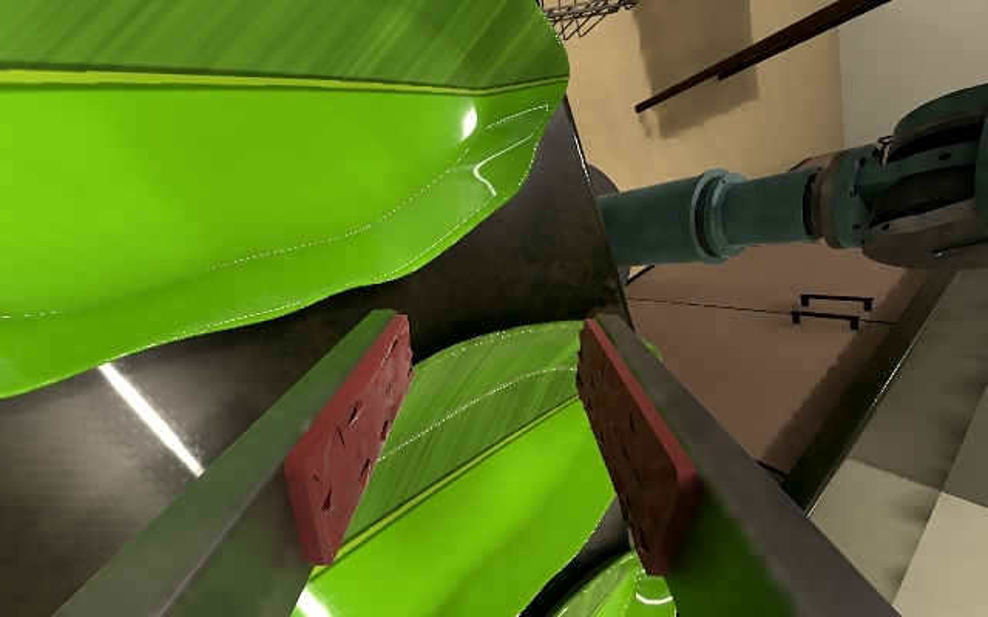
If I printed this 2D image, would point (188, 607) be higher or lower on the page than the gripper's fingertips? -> Point (188, 607) is lower in the 2D image.
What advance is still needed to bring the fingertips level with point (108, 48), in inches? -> About 2.0 in, forward only.
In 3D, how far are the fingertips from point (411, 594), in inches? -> The gap is 6.4 in.
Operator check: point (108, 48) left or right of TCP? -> Left!
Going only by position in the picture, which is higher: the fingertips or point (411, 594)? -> In the picture, the fingertips appear higher than point (411, 594).
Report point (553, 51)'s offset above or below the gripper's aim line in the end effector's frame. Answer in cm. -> Go 8.8 cm up.
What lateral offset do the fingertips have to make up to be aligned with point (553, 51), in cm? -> Should be 2.4 cm right.
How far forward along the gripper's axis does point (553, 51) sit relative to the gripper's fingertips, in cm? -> About 11.3 cm along the axis.
